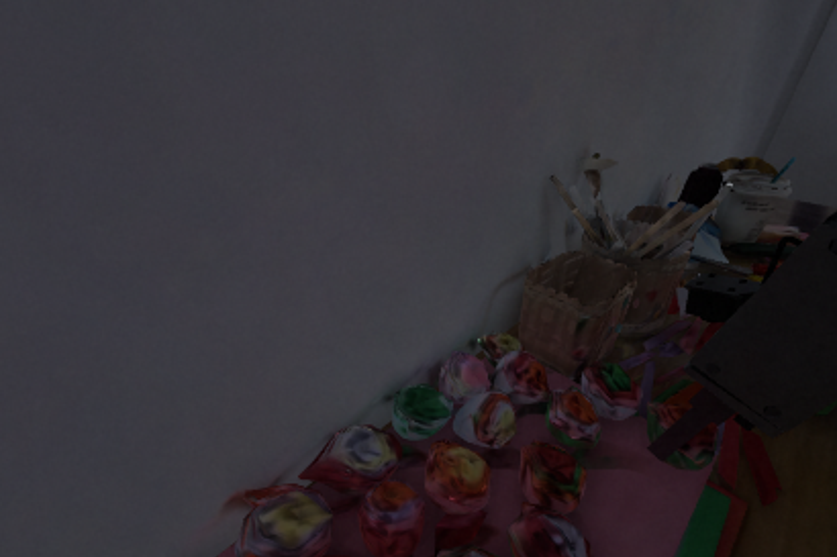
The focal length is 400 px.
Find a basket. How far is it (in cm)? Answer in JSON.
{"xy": [570, 300], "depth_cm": 35.8}
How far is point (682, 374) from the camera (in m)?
0.413
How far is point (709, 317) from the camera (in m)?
0.230
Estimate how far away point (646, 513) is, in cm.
27.8
